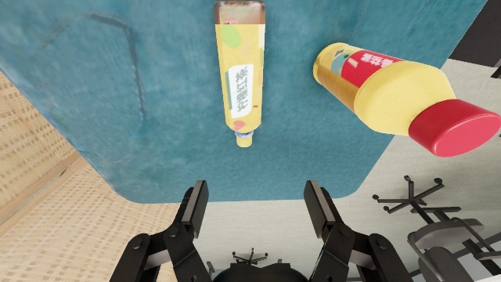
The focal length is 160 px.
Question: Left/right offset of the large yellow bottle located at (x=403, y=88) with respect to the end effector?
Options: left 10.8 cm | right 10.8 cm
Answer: right 10.8 cm

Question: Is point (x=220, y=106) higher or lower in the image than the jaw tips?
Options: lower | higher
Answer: higher

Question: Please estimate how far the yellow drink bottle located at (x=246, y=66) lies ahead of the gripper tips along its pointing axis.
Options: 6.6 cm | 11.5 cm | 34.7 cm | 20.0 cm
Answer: 11.5 cm

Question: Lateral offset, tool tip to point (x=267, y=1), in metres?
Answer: Right 0.016 m

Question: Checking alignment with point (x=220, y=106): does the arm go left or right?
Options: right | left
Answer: left

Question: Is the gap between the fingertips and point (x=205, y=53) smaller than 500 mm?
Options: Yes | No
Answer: Yes

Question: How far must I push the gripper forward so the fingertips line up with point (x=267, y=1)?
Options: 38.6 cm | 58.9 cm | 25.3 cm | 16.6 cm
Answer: 16.6 cm

